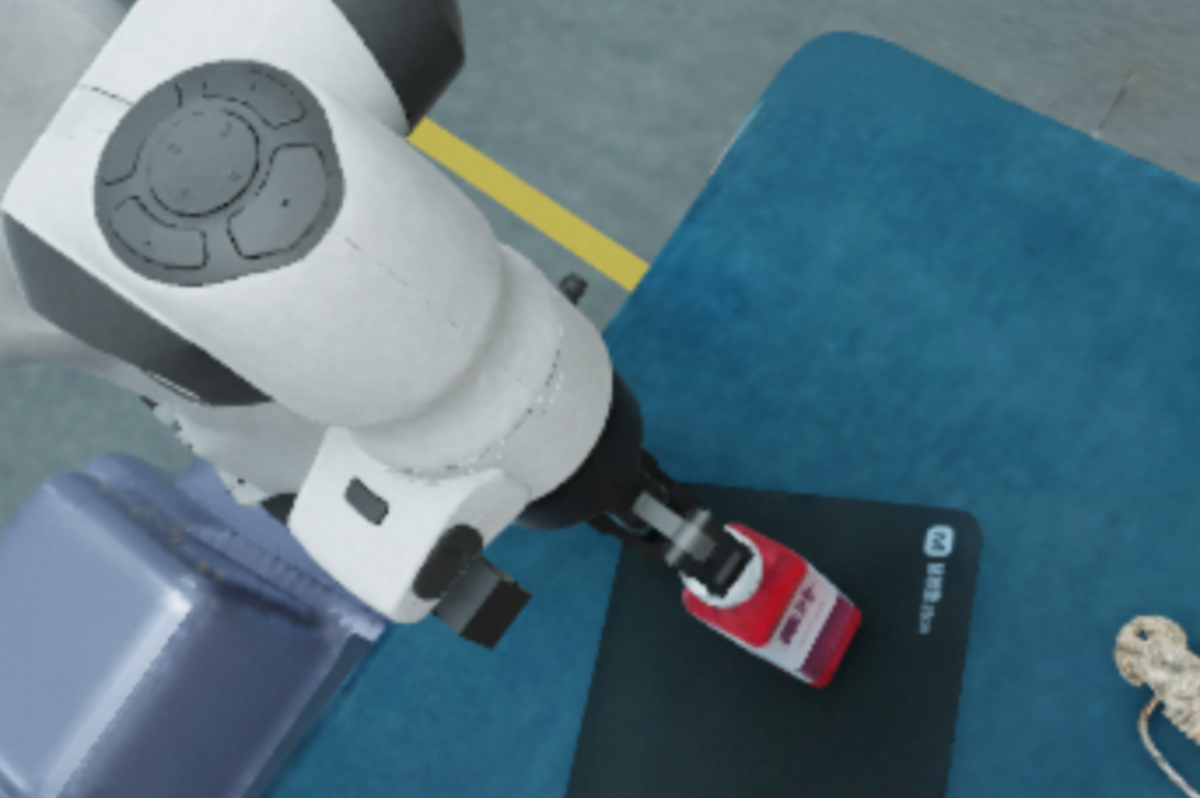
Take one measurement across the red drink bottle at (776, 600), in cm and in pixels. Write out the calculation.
Actual size ≈ 5.7 cm
Endpoints: (748, 647), (804, 557)
Size in the image = sqrt((804 - 748)^2 + (647 - 557)^2) = 106 px
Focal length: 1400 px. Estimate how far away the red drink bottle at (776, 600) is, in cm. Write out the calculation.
Distance from the camera = focal length * actual size / size in the image = 1400 * 5.7 / 106 = 75.3 cm
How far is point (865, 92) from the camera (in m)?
1.039
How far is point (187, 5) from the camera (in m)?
0.451
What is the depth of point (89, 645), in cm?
101.4
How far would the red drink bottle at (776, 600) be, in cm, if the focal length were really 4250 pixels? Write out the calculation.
Distance from the camera = focal length * actual size / size in the image = 4250 * 5.7 / 106 = 228.5 cm
